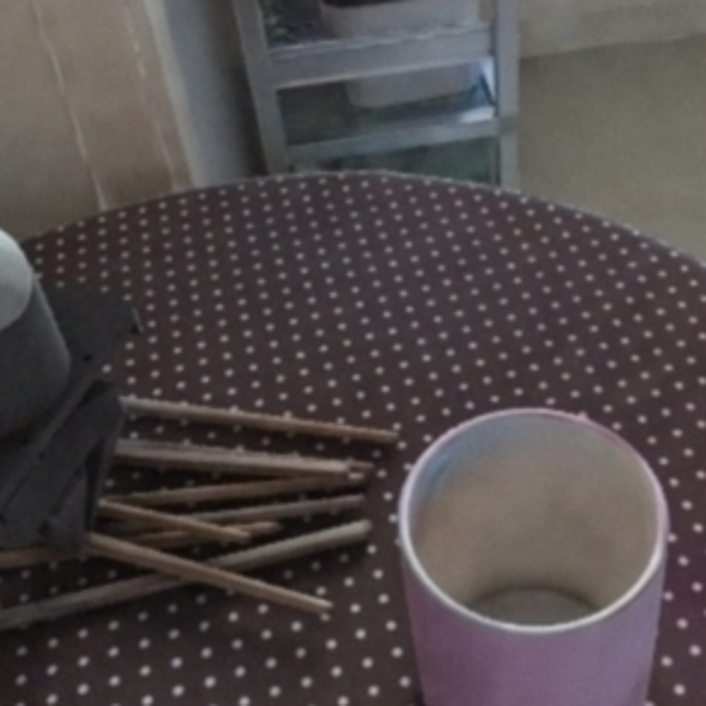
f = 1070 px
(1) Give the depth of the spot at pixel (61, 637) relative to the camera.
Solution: about 44.5 cm
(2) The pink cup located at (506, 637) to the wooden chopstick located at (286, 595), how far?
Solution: about 14.5 cm
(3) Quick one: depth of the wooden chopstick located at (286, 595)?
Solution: about 43.1 cm
